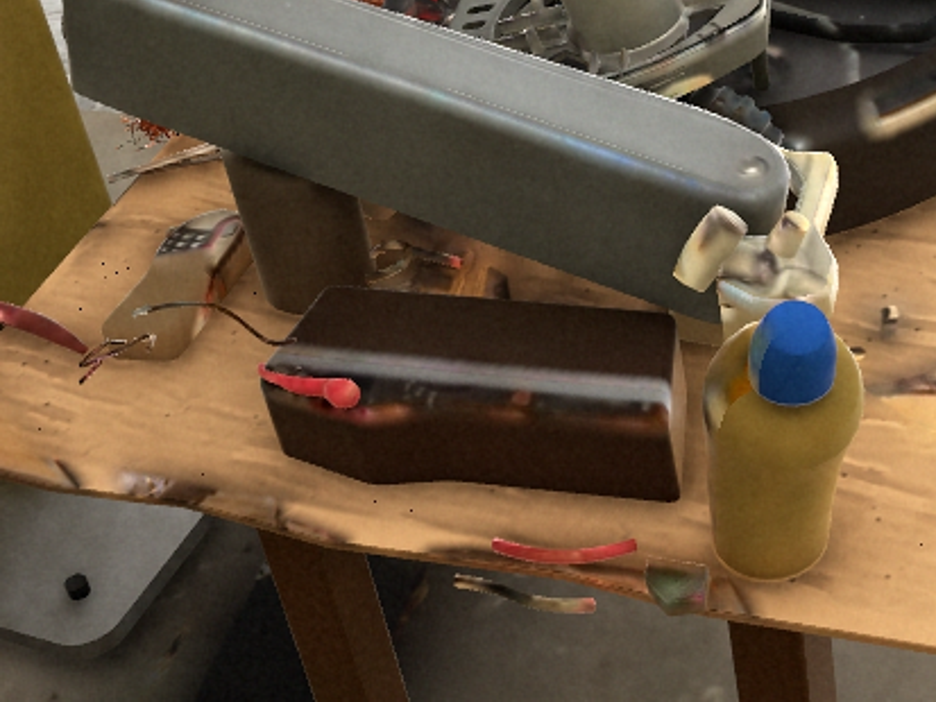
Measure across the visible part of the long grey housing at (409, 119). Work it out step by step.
True size ≈ 8.1 cm
Opposite edges: (379, 205), (443, 27)
Apparent size = √((443 - 379)² + (205 - 27)²) = 189 px
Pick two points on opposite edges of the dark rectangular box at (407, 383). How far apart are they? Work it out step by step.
True size ≈ 8.4 cm
Opposite edges: (401, 484), (413, 292)
Apparent size = √((413 - 401)² + (484 - 292)²) = 192 px
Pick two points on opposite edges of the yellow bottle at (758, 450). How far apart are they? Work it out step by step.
True size ≈ 5.1 cm
Opposite edges: (705, 450), (847, 450)
Apparent size = 847 - 705 = 142 px
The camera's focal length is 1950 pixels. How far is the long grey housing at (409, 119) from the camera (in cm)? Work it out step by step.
Depth = focal length × true size / apparent size = 1950 × 8.1 / 189 = 83.6 cm
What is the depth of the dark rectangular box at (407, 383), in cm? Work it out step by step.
Depth = focal length × true size / apparent size = 1950 × 8.4 / 192 = 85.3 cm
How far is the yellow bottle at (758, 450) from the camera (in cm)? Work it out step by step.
Depth = focal length × true size / apparent size = 1950 × 5.1 / 142 = 70.0 cm
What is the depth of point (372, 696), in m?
1.031
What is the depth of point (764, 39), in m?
0.832
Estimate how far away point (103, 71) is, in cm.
87.1
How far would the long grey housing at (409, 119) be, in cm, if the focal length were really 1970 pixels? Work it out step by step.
Depth = focal length × true size / apparent size = 1970 × 8.1 / 189 = 84.4 cm
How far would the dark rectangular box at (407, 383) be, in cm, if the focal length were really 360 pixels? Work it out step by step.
Depth = focal length × true size / apparent size = 360 × 8.4 / 192 = 15.8 cm
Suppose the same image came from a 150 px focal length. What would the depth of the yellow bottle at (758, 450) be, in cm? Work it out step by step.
Depth = focal length × true size / apparent size = 150 × 5.1 / 142 = 5.4 cm
